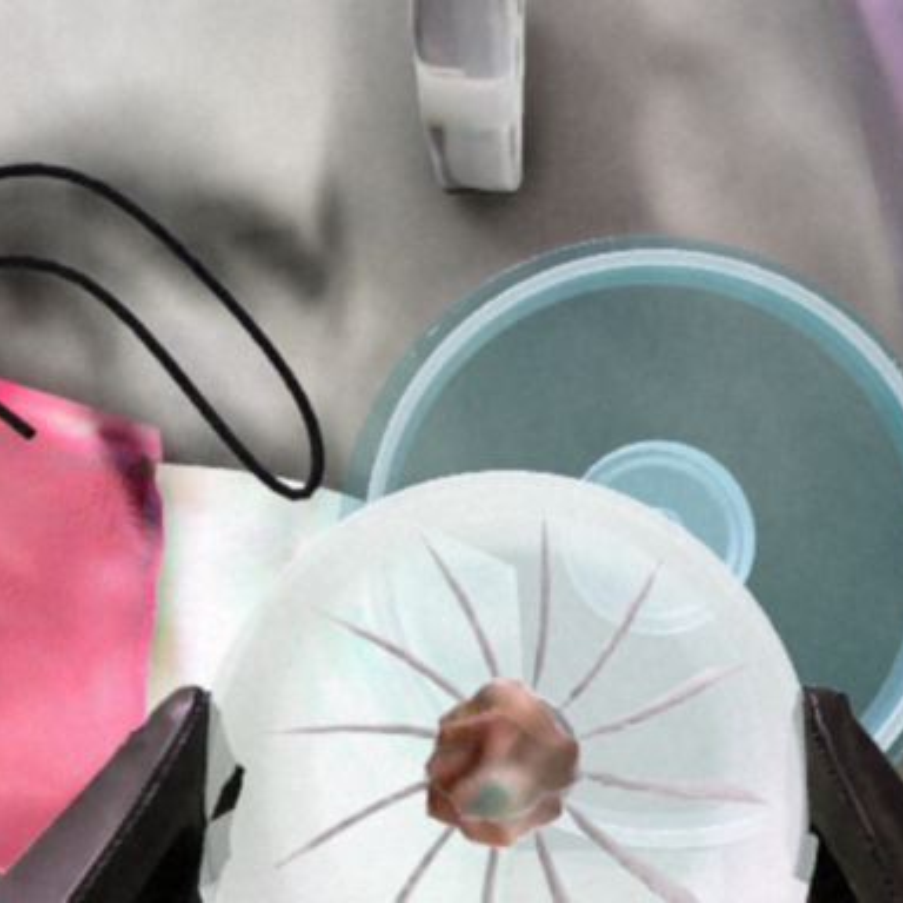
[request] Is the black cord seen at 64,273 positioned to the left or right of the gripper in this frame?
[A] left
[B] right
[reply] A
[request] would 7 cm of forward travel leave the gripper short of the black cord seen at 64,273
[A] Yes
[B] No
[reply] A
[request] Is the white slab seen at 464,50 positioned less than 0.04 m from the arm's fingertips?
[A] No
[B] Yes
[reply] A
